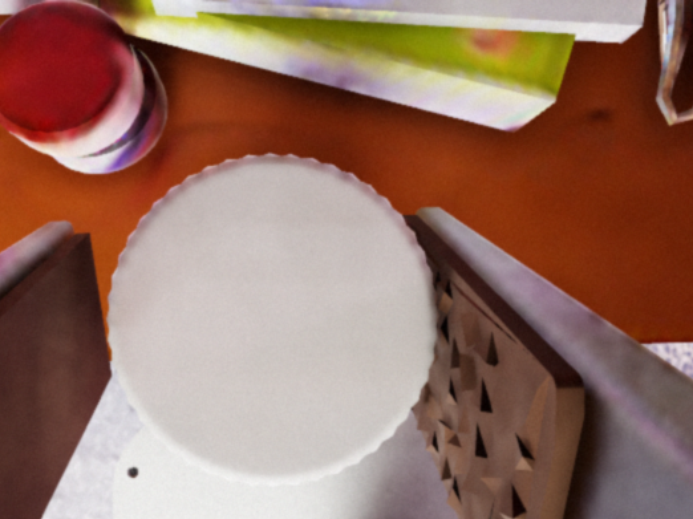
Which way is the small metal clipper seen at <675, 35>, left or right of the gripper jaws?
right
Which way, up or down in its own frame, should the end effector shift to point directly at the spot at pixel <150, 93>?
up
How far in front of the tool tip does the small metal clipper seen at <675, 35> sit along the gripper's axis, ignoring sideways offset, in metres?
0.056 metres
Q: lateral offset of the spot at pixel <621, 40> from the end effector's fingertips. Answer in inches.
2.9 inches to the right
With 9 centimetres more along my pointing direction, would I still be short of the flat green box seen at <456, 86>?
no
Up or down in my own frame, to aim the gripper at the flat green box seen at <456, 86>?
up
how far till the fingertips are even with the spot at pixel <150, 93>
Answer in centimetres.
4.9 centimetres
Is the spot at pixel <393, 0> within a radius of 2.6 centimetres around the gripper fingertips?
no
